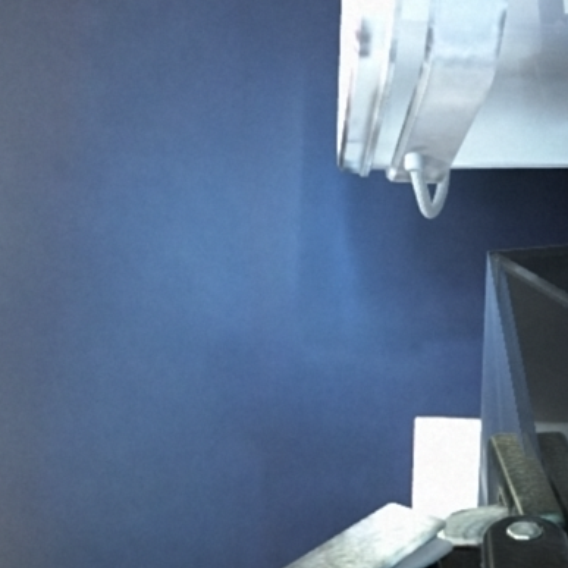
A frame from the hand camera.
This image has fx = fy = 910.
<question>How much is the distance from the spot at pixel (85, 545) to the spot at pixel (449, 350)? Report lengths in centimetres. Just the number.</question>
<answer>27.6</answer>
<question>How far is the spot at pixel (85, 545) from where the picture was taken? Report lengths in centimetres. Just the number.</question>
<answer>59.7</answer>
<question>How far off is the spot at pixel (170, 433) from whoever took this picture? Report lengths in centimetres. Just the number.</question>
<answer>61.0</answer>
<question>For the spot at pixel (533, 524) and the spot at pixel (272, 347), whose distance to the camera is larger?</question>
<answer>spot at pixel (272, 347)</answer>
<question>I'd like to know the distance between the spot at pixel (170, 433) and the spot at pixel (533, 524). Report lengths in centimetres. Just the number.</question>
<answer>50.7</answer>
